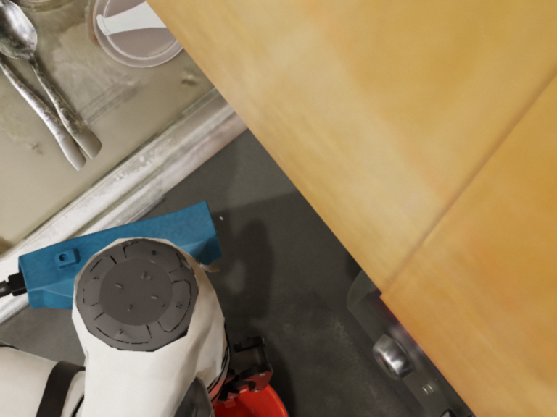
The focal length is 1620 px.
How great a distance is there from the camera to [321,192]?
2.469ft

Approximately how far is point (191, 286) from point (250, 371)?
243mm

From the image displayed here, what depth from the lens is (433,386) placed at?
1161 millimetres

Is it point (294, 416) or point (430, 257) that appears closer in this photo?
point (430, 257)

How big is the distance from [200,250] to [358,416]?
26.0cm

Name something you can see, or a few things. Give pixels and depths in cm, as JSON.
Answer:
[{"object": "spoon", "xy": [17, 33], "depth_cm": 145.1}, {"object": "fork", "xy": [54, 127], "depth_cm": 143.0}]

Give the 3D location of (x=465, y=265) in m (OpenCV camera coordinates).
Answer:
(0.061, 0.019, 0.530)

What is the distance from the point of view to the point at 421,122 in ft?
1.465

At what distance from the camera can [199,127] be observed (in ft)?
4.286

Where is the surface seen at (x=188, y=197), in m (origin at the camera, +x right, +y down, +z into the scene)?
(-0.072, -0.009, 1.303)

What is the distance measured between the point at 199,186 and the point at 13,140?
221 millimetres

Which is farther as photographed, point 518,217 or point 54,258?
point 54,258

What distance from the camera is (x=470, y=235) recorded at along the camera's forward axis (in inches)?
19.12

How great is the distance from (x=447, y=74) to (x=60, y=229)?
943 millimetres

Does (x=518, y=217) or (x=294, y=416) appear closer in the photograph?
(x=518, y=217)

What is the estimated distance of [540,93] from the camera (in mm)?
325

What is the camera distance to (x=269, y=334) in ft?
4.228

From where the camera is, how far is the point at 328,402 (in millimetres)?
1282
